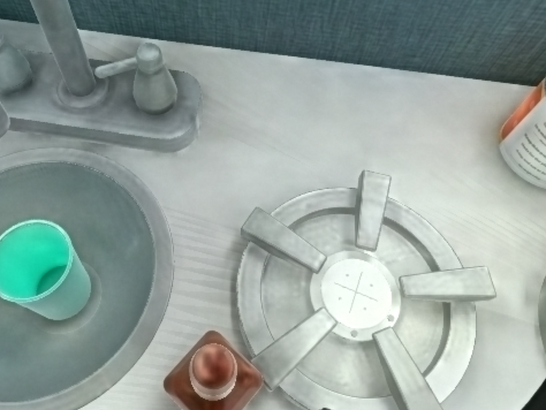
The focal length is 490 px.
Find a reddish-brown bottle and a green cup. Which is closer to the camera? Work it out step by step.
Reddish-brown bottle: at (218, 378), depth ~ 15.8 cm
Green cup: at (35, 248), depth ~ 30.8 cm
Depths: 15.8 < 30.8
Closer: reddish-brown bottle
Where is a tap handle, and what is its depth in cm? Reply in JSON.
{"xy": [150, 65], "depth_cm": 27.9}
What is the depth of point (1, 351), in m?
0.303
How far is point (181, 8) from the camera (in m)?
0.335
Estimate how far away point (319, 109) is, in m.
0.333
